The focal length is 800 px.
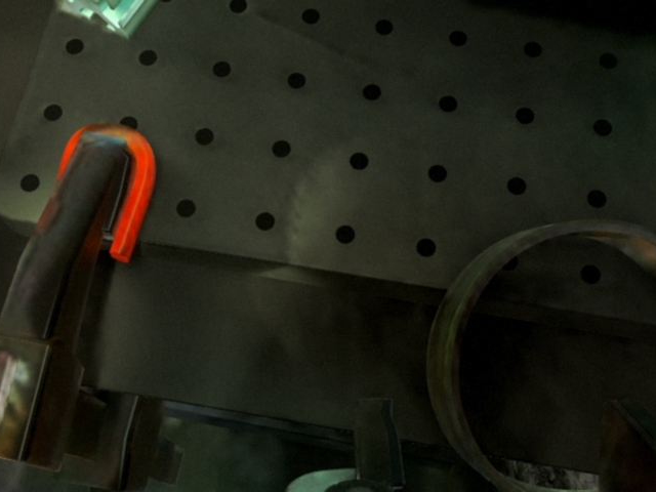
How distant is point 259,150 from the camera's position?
258 millimetres

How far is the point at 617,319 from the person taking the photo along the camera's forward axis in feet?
0.79

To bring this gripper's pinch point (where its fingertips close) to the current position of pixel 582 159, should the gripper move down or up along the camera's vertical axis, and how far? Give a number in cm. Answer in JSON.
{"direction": "up", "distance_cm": 6.8}

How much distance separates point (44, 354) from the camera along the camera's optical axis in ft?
0.67

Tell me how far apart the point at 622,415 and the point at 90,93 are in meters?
0.19

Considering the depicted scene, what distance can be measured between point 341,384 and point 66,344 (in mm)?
83

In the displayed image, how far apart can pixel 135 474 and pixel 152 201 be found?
0.11 m

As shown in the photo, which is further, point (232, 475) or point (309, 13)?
point (232, 475)

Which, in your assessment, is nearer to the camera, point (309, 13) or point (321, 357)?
point (321, 357)

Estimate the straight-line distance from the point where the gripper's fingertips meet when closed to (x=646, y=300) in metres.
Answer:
0.10

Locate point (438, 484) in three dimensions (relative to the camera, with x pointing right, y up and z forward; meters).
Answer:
(0.145, -0.313, 1.046)

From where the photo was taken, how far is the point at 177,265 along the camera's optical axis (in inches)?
10.18

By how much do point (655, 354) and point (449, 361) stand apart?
76 millimetres

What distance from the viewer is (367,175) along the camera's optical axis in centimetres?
25.5

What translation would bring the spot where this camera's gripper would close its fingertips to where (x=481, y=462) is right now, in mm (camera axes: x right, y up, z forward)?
(8, -19, 51)

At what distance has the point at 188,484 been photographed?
1047mm

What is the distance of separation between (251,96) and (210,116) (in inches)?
0.59

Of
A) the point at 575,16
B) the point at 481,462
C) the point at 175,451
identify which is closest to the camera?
the point at 481,462

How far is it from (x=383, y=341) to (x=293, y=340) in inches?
1.12

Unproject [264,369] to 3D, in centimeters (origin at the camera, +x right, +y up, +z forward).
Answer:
(-2.0, -3.8, 24.8)

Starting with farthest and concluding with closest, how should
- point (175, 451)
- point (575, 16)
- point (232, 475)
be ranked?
point (232, 475)
point (175, 451)
point (575, 16)

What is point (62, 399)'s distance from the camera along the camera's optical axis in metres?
0.21

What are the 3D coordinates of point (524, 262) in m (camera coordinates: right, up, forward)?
(0.061, -0.005, 0.245)

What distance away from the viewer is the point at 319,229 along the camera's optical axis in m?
0.25

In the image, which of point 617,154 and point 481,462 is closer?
point 481,462

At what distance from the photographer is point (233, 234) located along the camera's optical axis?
9.79 inches

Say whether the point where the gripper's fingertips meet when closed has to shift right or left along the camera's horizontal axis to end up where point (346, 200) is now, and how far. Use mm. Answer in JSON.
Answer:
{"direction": "left", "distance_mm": 28}
